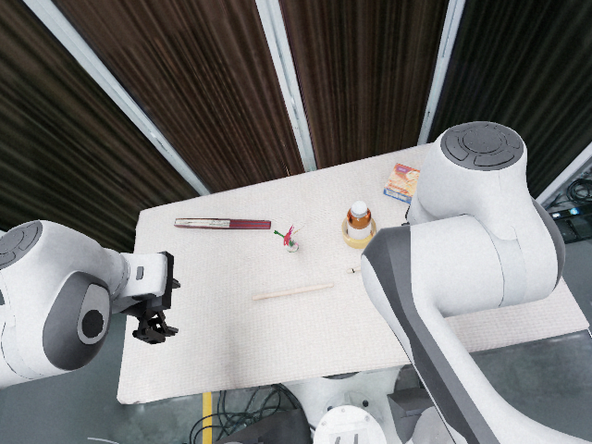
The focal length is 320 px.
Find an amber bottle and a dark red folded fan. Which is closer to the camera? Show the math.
Amber bottle: pixel (363, 227), depth: about 82.8 cm
Dark red folded fan: pixel (201, 223), depth: about 104.2 cm
Compare the depths: 82.8 < 104.2
Closer to the camera: amber bottle
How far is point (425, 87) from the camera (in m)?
1.149
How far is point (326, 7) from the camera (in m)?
0.763
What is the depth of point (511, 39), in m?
0.851
